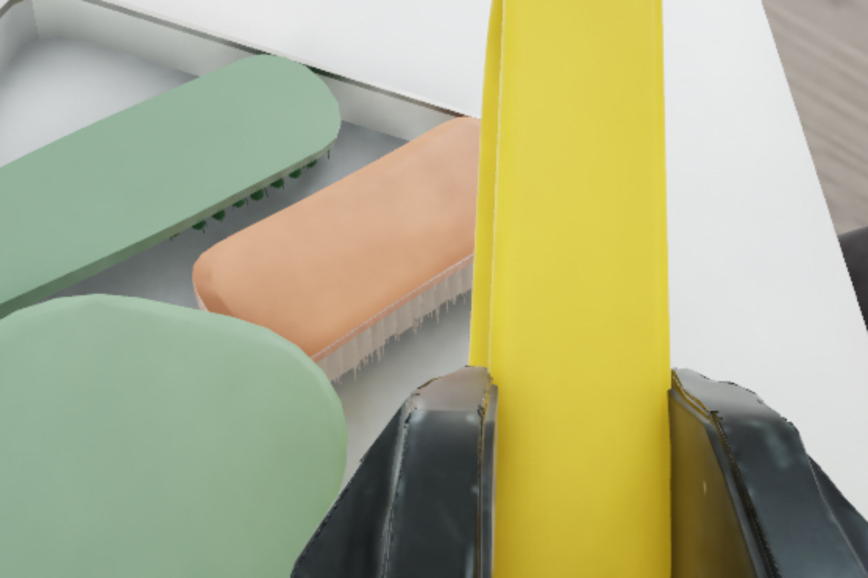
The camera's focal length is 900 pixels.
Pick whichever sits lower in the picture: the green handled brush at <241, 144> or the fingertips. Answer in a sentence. In the picture, the fingertips appear lower than the green handled brush at <241, 144>.
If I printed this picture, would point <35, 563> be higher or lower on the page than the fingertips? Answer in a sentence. Point <35, 563> is lower in the picture.
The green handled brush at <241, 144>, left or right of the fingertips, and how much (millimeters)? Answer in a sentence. The lateral move that lines the hand up with the green handled brush at <241, 144> is 74 mm left.
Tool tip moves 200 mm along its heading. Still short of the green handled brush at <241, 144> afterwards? No.
